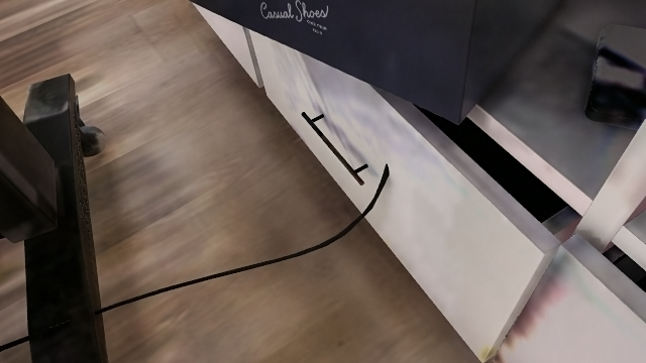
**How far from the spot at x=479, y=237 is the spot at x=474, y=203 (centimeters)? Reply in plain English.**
Looks like 4 cm.

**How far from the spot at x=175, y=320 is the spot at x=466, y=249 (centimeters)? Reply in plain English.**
Looks like 48 cm.

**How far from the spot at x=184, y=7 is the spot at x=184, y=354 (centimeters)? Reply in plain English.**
Looks like 85 cm.

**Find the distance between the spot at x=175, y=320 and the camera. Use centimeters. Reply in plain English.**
The camera is 72 cm from the spot at x=175, y=320.

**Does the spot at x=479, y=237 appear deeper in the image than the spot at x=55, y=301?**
No

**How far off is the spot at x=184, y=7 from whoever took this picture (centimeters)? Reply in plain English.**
119 cm from the camera.

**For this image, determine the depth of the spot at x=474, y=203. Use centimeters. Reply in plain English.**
Roughly 37 cm from the viewpoint.

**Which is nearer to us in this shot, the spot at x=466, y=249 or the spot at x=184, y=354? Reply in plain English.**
The spot at x=466, y=249 is the nearer one.

